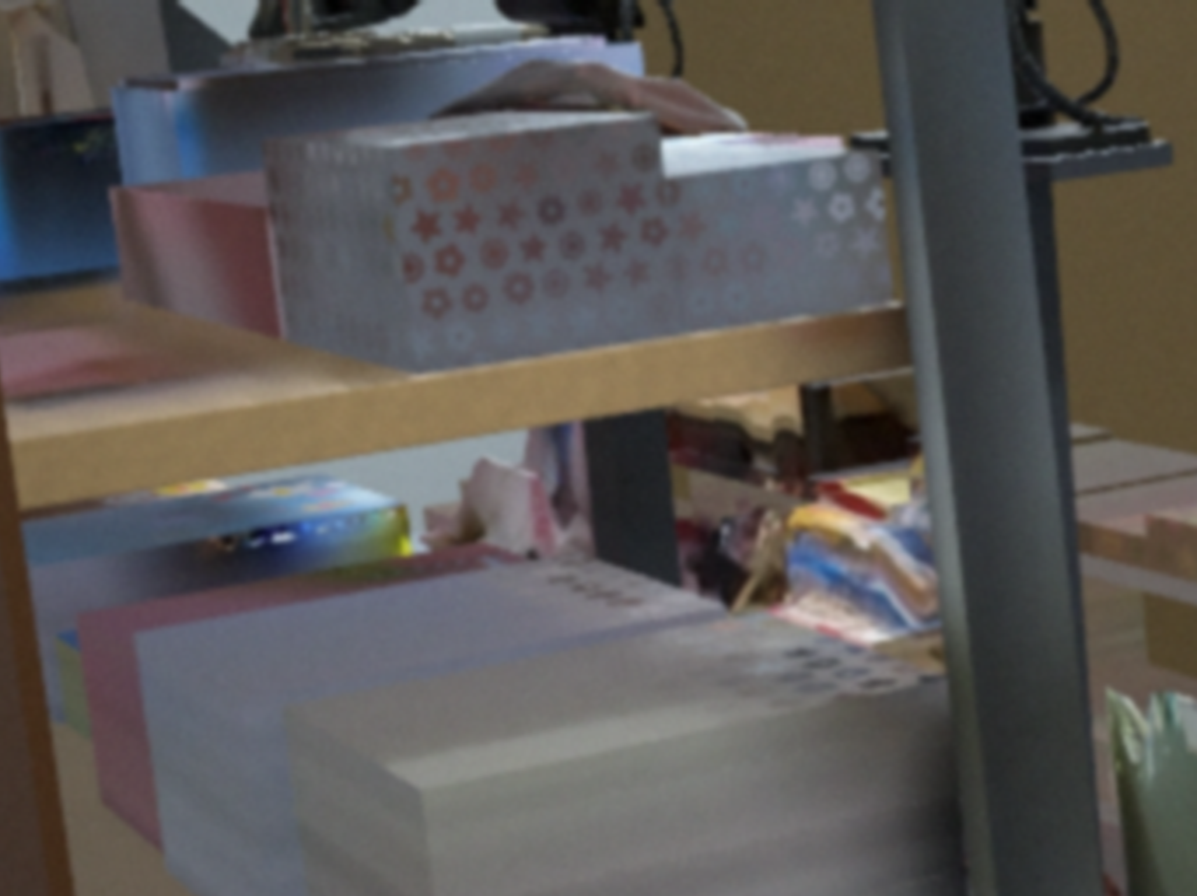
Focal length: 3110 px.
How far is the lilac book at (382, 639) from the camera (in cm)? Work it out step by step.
Physical size ≈ 21.5 cm
Edge pixels: (179, 677), (671, 587)
Size in the image = sqrt((671 - 179)^2 + (677 - 587)^2) = 500 px
Depth = focal length * physical size / size in the image = 3110 * 21.5 / 500 = 133.7 cm
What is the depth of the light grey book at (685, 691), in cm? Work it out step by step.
Physical size ≈ 21.4 cm
Edge pixels: (343, 760), (878, 653)
Size in the image = sqrt((878 - 343)^2 + (760 - 653)^2) = 546 px
Depth = focal length * physical size / size in the image = 3110 * 21.4 / 546 = 121.9 cm
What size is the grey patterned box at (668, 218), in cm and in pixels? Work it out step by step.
Physical size ≈ 22.9 cm
Edge pixels: (277, 263), (881, 194)
Size in the image = sqrt((881 - 277)^2 + (263 - 194)^2) = 608 px
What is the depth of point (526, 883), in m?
1.100
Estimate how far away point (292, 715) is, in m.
1.209
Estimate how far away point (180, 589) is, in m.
1.706
